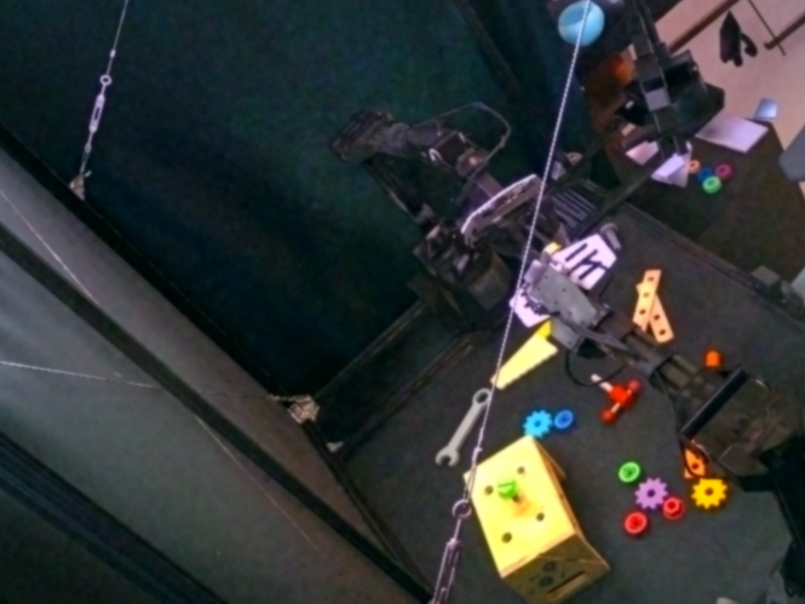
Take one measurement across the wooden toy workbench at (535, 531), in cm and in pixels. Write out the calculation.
Real span ≈ 23.8 cm
Edge pixels: (497, 452), (567, 597)
Apparent span = √((567 − 497)² + (597 − 452)²) = 161 px
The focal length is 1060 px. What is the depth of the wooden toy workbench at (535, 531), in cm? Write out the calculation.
Distance from the camera = focal length × real span / apparent span = 1060 × 23.8 / 161 = 156.7 cm
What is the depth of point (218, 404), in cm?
152.6
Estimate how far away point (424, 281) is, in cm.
217.8
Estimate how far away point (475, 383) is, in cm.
196.8
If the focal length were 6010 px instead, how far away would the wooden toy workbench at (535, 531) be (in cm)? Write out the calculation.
Distance from the camera = focal length × real span / apparent span = 6010 × 23.8 / 161 = 888.4 cm
